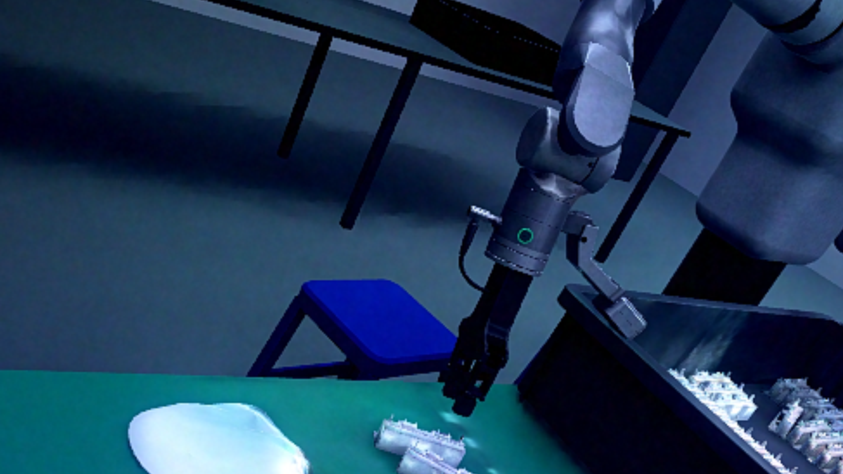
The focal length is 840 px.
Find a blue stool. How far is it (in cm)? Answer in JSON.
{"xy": [376, 343], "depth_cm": 165.4}
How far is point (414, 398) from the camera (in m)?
0.943
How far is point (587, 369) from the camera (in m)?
0.952
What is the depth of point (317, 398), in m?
0.872
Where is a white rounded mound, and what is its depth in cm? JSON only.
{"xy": [194, 450], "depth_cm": 71.0}
